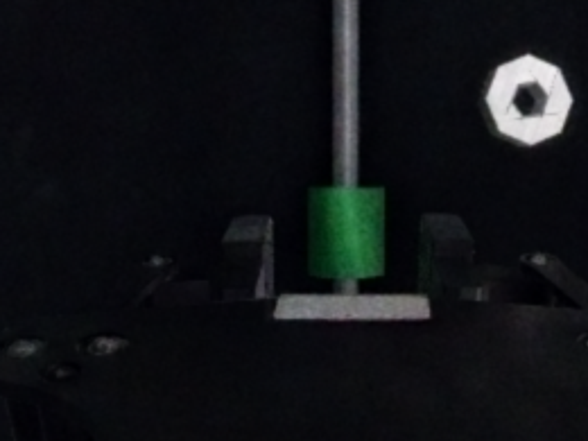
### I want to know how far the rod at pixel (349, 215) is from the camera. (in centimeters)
16.8 centimeters

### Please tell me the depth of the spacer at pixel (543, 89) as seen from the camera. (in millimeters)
170 millimeters

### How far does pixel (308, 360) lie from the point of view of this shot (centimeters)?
7.6 centimeters

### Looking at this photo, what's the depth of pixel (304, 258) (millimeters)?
189 millimeters

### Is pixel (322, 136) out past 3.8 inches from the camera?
Yes

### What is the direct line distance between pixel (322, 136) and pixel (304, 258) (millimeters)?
33 millimeters

